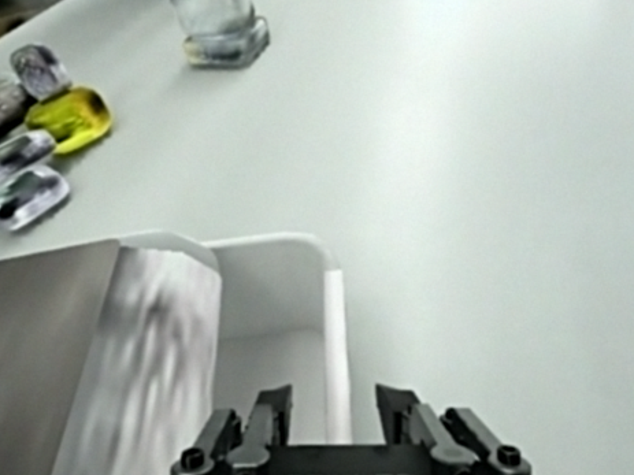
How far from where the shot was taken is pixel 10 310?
0.204 metres

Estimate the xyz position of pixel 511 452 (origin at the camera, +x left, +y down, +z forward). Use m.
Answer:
(-0.047, 0.051, 0.104)

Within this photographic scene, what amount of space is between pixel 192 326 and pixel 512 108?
40.9 cm

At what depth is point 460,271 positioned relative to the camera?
1.091 ft

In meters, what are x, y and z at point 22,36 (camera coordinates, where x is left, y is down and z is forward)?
(0.612, -0.427, 0.902)

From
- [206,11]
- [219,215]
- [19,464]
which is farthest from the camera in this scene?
[206,11]

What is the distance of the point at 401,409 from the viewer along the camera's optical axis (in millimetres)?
162

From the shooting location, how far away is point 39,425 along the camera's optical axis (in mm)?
163

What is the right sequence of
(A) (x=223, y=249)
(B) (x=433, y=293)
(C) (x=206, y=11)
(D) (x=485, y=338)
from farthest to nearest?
(C) (x=206, y=11), (B) (x=433, y=293), (D) (x=485, y=338), (A) (x=223, y=249)

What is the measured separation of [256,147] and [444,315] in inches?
11.45

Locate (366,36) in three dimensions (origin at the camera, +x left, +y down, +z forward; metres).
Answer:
(-0.077, -0.307, 0.631)

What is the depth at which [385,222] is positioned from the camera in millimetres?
380

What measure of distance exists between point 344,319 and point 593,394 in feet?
0.545

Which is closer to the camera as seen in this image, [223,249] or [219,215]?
[223,249]

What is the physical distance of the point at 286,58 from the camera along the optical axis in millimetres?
628

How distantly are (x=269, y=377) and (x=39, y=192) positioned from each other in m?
0.334

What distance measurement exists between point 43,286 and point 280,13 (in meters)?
0.691

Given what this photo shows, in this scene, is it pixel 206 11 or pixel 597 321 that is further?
pixel 206 11

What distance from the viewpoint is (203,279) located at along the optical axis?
0.240 m

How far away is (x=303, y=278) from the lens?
284 mm

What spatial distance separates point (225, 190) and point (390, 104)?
0.721 feet

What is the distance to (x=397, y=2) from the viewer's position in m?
0.695

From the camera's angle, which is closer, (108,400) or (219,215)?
(108,400)
